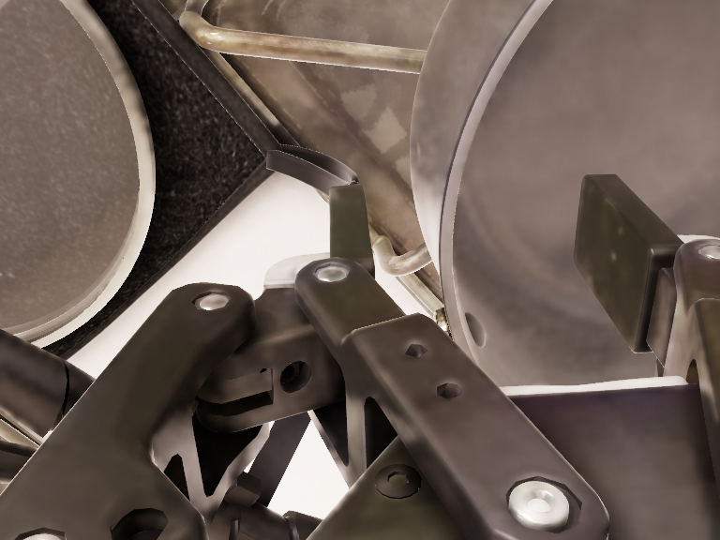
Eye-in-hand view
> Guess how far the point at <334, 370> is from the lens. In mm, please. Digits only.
124
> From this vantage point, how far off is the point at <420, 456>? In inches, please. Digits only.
3.3
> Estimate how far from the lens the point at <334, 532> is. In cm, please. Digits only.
7.9
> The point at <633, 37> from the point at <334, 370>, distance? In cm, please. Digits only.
16.0
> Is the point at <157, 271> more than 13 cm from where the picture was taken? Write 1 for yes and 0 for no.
1
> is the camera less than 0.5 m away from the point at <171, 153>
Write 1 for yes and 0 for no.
1
